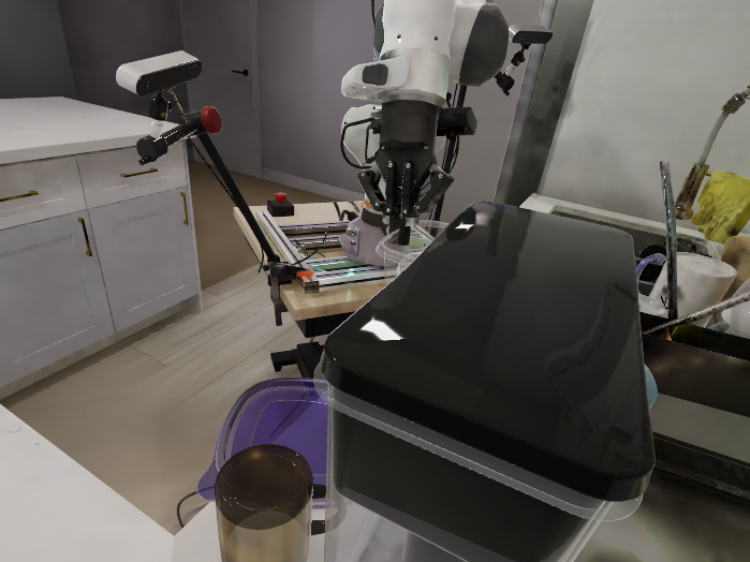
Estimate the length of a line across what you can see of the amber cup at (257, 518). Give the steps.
Actual span ≈ 7.0 cm
Endpoints: (216, 518), (312, 518)
Span in pixels = 312 - 216 = 96 px
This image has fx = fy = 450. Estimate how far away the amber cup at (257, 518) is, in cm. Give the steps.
Depth = focal length · actual span / span in pixels = 450 · 7.0 / 96 = 32.8 cm
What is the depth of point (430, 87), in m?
0.533
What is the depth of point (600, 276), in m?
0.277
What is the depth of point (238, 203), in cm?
99.2
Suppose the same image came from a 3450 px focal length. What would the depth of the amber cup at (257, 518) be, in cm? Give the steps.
Depth = focal length · actual span / span in pixels = 3450 · 7.0 / 96 = 251.6 cm
